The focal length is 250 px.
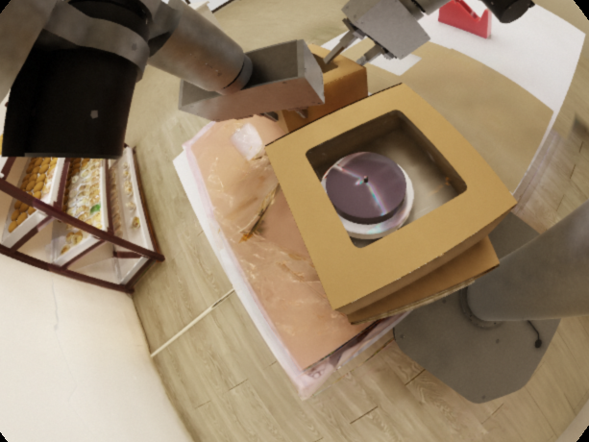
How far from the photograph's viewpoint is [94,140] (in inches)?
3.21

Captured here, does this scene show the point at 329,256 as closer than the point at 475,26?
Yes

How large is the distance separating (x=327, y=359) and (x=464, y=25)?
0.861 m

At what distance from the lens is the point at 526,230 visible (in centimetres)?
55.9

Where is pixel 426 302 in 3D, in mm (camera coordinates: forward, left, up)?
(239, -147, -90)

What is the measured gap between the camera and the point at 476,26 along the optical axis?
395 millimetres

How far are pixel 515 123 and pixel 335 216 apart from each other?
0.453m

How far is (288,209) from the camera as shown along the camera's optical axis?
0.363m

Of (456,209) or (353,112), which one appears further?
(353,112)

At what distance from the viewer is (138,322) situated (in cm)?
141.3

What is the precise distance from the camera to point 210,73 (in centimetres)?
16.0

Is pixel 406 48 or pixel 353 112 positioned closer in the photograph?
pixel 353 112

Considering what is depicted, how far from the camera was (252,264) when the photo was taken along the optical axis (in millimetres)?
352

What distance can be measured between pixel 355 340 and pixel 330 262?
17.3 centimetres

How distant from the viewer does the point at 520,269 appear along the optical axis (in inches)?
11.80

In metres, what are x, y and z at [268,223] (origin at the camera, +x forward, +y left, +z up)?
(0.365, 0.038, -0.004)

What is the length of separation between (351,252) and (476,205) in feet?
0.319
